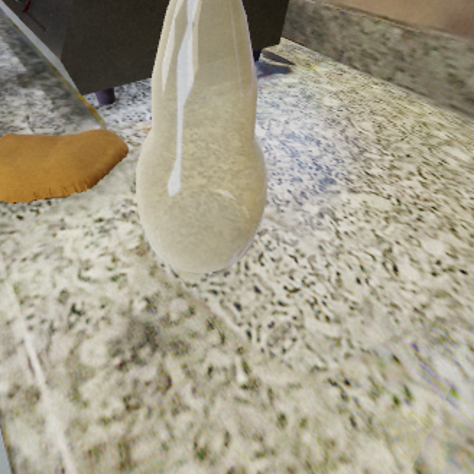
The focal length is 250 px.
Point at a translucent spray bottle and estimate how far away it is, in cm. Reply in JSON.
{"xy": [197, 129], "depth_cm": 11.5}
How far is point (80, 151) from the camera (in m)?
0.237
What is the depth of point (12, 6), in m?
0.341
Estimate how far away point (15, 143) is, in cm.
23.7
